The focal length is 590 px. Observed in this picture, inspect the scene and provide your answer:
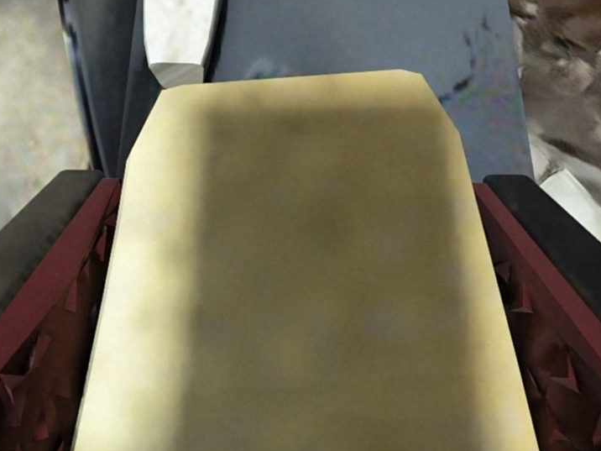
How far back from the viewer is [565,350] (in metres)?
0.044

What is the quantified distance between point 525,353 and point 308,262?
0.020m

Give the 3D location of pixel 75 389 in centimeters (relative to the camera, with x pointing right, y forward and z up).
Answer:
(-2.0, 5.2, -1.5)

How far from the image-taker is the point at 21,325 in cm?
4.2

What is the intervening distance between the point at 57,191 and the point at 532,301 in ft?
0.156

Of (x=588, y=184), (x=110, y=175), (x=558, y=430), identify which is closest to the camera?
(x=558, y=430)

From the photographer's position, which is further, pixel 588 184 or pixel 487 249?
pixel 588 184

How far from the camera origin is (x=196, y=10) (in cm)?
16.4

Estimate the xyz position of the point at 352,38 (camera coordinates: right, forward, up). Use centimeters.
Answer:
(1.7, 19.0, 6.1)

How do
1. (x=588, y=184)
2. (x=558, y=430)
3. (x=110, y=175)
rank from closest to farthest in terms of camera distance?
(x=558, y=430), (x=110, y=175), (x=588, y=184)

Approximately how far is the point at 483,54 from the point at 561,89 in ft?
2.972

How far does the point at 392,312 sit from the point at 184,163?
0.077 feet

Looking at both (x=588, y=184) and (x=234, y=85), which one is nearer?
(x=234, y=85)

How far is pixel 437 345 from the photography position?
4.9 cm

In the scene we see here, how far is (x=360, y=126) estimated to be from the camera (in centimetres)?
5.6

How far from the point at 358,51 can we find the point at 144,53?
0.227 feet

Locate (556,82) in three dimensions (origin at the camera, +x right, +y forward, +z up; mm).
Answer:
(428, 998, 240)

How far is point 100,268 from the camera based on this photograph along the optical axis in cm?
5.9

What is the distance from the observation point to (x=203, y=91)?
2.32 inches

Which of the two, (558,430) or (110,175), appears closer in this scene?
(558,430)

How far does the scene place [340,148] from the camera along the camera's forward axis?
5.5cm

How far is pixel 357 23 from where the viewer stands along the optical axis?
0.191 metres
